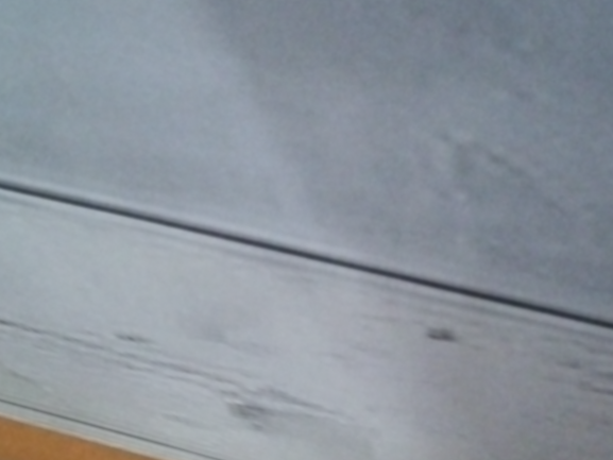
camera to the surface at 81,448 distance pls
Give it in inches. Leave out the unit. 9.1
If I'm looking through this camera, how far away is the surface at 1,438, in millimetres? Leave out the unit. 235
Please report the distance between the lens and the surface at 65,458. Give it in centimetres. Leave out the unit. 23.0
